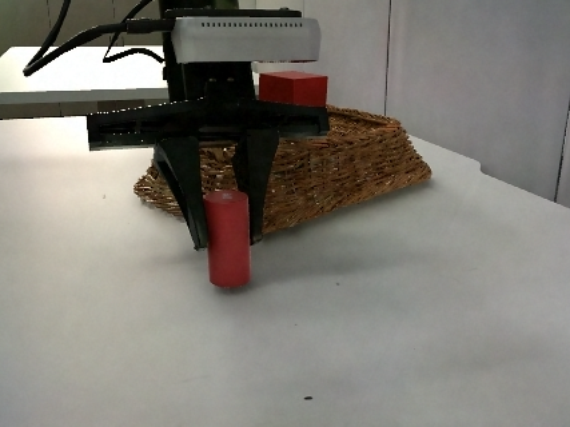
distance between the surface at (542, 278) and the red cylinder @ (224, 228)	23.1 cm
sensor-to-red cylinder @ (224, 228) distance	38.9 cm
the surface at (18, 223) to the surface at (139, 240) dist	12.2 cm
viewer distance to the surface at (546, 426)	27.5 cm
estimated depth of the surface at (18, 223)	53.7 cm
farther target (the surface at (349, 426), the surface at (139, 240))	the surface at (139, 240)
